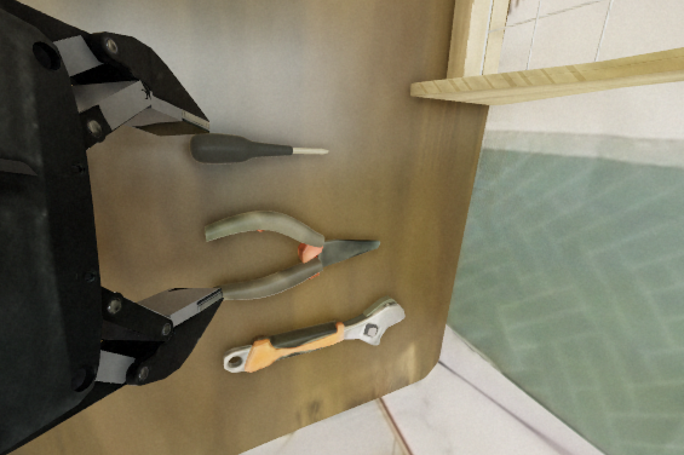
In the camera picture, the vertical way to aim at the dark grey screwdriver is up.
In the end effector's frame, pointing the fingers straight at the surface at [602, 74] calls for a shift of 235 millimeters right and 85 millimeters up.
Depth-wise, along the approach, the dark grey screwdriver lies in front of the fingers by 52 millimeters.
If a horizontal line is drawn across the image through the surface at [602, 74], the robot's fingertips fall below it.
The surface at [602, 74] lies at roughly 183 millimeters from the camera.
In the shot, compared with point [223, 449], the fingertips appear higher.
